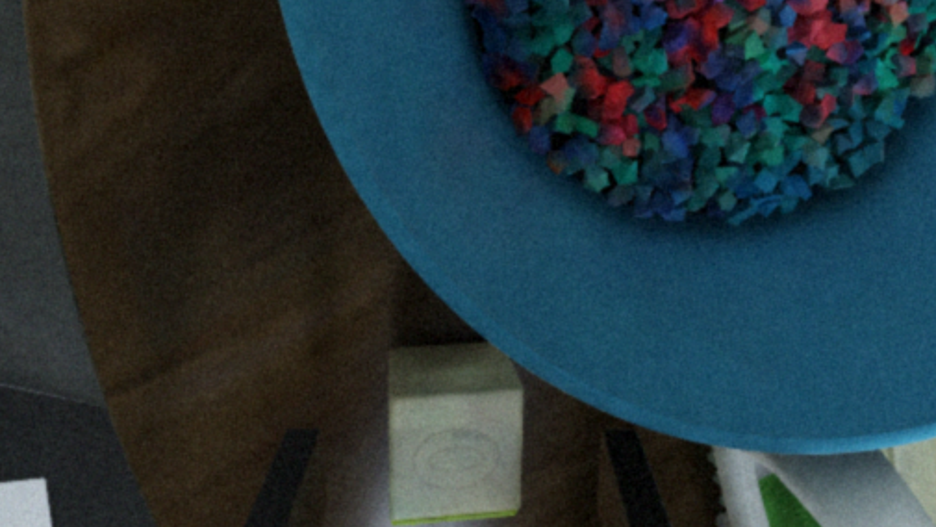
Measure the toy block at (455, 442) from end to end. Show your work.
Actual size: about 3.9 cm
Endpoints: (454, 343), (457, 520)
Size in the image = sqrt((457 - 454)^2 + (520 - 343)^2) = 177 px
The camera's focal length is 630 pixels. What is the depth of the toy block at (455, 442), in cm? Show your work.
Depth = focal length * actual size / size in the image = 630 * 3.9 / 177 = 13.9 cm
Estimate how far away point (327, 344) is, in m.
0.157
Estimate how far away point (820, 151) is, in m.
0.144
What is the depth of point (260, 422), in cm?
15.7
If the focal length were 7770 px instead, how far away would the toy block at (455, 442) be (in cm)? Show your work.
Depth = focal length * actual size / size in the image = 7770 * 3.9 / 177 = 171.2 cm
